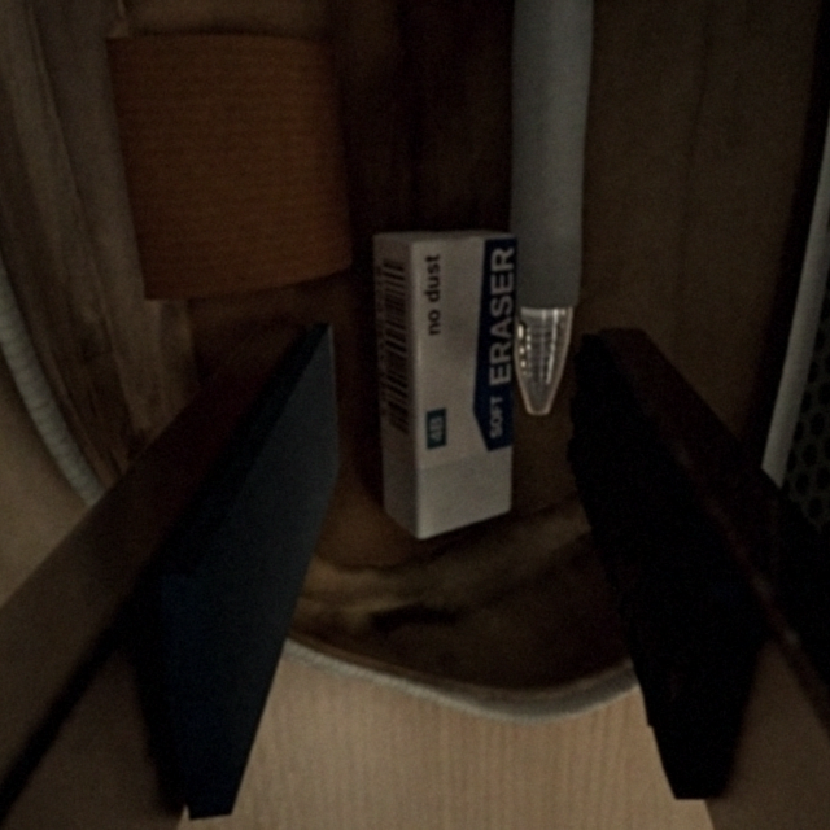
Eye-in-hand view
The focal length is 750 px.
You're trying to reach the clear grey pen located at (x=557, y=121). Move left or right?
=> Right
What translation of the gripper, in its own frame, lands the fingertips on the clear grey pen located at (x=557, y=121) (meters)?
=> 0.015m right, then 0.033m up, then 0.020m forward
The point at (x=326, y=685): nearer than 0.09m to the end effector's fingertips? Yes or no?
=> Yes
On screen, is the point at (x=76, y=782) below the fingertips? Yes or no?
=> Yes
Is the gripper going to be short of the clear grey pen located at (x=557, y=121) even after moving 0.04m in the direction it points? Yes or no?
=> No
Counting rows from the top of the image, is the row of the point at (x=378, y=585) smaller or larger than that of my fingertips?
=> Larger
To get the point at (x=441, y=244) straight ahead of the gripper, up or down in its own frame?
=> Up
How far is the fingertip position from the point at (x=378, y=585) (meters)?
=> 0.036m
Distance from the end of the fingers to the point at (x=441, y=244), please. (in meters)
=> 0.020m
